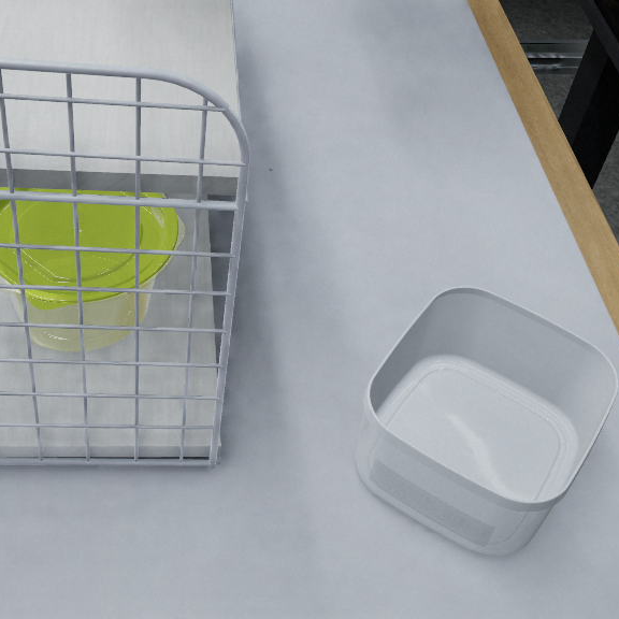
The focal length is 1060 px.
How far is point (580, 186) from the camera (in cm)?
80.7
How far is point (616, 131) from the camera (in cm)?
102.3
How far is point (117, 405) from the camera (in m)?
0.565
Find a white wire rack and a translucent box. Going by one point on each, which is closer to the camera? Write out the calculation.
White wire rack: at (36, 120), depth ≈ 42.5 cm
Translucent box: at (437, 416), depth ≈ 60.8 cm
Depths: 42.5 < 60.8
Answer: white wire rack
